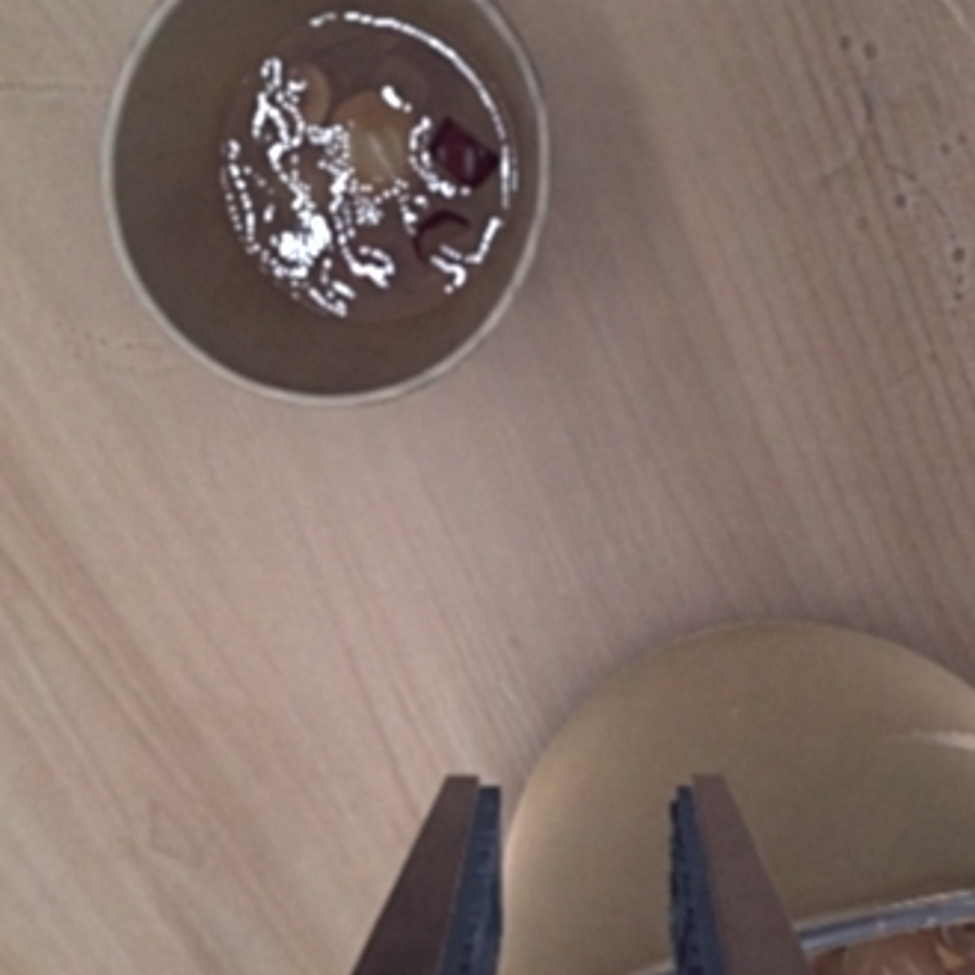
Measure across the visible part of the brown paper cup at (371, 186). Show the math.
Real size ≈ 7.0 cm
Opposite edges: (121, 61), (531, 266)
Size in pixels = √((531 − 121)² + (266 − 61)²) = 458 px
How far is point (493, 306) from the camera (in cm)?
20.9
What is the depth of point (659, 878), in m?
0.226
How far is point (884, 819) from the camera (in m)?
0.223
